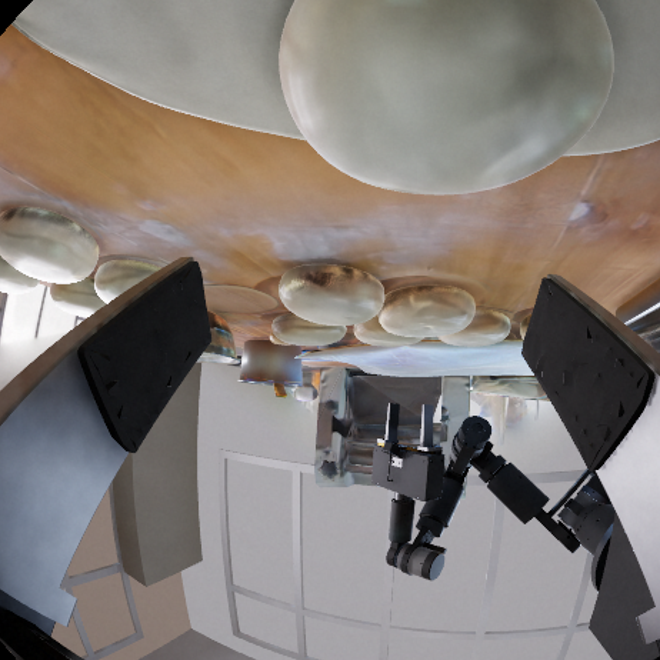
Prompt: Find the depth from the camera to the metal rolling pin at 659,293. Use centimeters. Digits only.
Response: 18.7

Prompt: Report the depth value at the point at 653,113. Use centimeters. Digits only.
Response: 6.1

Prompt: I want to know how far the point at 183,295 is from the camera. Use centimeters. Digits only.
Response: 7.4

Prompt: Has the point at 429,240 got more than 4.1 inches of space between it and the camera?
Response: Yep

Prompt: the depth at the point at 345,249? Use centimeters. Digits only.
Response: 23.7

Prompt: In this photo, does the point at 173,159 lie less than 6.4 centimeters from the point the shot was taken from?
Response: Nope

